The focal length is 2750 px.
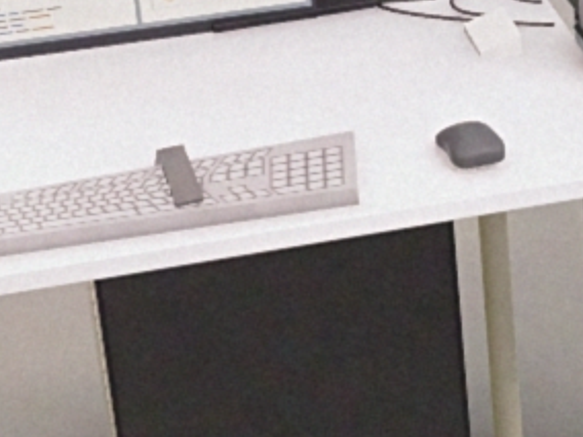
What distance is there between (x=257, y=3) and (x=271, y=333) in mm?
476

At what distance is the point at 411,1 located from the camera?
331.3 centimetres

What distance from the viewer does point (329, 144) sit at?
2.923 meters

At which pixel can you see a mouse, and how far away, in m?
[481,150], 2.866 m

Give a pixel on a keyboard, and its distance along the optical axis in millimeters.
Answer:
[27,212], 2846 millimeters

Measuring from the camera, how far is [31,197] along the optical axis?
113.21 inches

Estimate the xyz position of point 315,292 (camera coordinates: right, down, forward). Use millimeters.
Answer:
(30, 94, 3498)

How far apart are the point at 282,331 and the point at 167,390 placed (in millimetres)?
175

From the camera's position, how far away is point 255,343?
3.535 m

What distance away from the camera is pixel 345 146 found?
291.4cm

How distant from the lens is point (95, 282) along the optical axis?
350.5 cm

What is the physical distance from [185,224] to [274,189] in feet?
0.326

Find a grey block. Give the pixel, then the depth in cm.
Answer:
[171, 159], 292.2 cm

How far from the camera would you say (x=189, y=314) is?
3520 millimetres

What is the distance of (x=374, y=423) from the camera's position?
3.581 metres

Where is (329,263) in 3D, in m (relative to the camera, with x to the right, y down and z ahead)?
(0.048, 0.057, 3.478)
